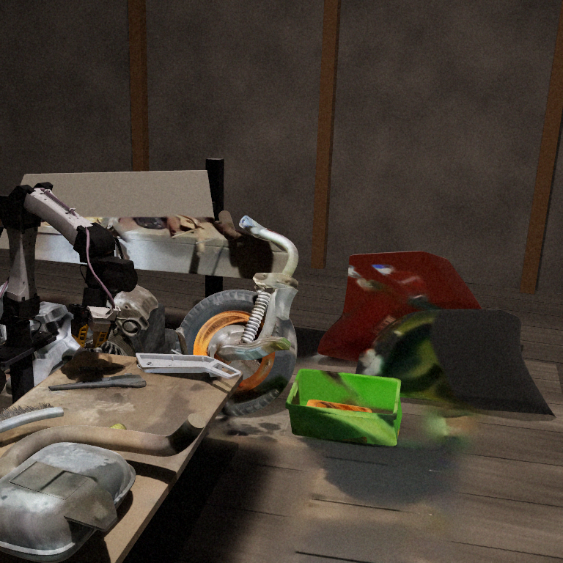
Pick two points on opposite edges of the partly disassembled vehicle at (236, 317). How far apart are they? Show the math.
True size ~ 31.8 cm
Opposite edges: (204, 298), (296, 351)
Size in pixels = sqrt((296 - 204)**2 + (351 - 298)**2) = 106 px
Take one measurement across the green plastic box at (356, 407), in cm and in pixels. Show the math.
True size ~ 34.7 cm
Opposite edges: (286, 400), (401, 412)
Size in pixels = sqrt((401 - 286)**2 + (412 - 400)**2) = 116 px
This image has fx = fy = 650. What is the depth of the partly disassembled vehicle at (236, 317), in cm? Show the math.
Depth = focal length * true size / size in pixels = 650 * 31.8 / 106 = 195.0 cm
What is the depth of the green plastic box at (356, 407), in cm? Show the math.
Depth = focal length * true size / size in pixels = 650 * 34.7 / 116 = 194.4 cm
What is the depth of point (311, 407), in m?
1.781
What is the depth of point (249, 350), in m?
1.848
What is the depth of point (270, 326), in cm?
188.5
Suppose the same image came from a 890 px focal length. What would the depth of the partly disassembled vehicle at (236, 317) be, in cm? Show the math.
Depth = focal length * true size / size in pixels = 890 * 31.8 / 106 = 267.0 cm
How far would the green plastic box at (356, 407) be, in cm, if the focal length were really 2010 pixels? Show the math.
Depth = focal length * true size / size in pixels = 2010 * 34.7 / 116 = 601.3 cm
